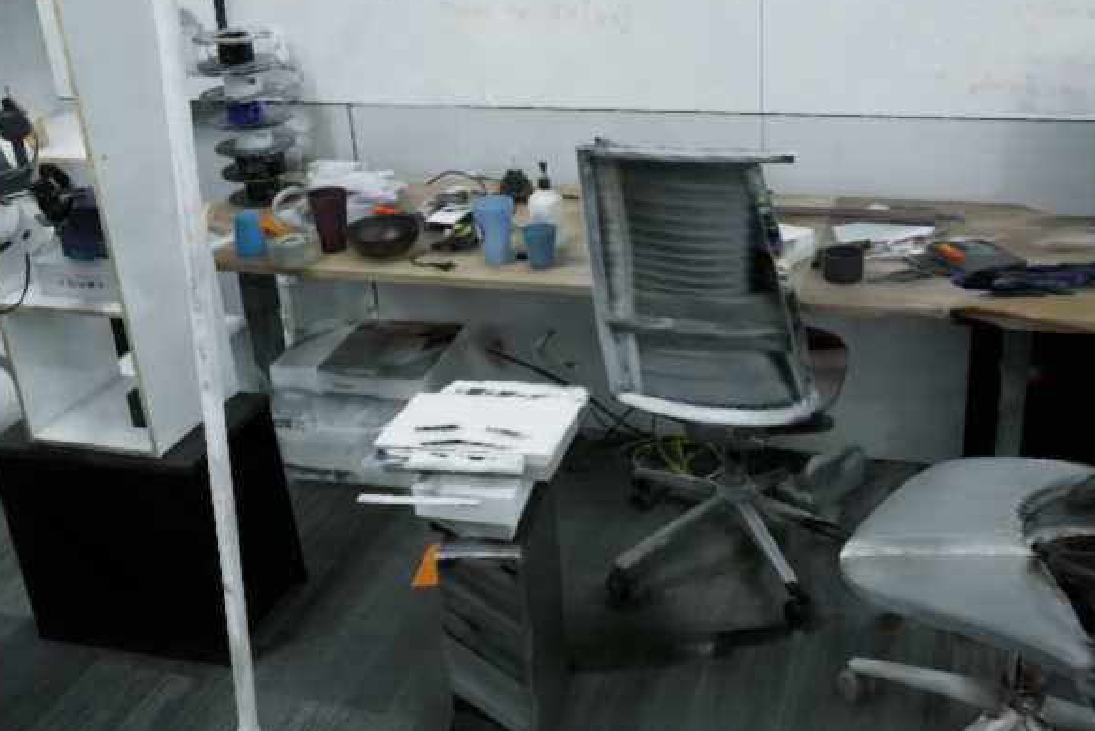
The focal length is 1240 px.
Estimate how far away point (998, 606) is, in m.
1.87
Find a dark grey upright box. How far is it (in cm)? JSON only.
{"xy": [489, 684], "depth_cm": 215.5}
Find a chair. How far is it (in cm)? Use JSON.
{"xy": [675, 346], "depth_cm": 242.8}
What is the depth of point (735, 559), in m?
2.83
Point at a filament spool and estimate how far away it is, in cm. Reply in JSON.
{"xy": [230, 51], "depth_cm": 303.9}
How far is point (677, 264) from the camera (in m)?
2.34
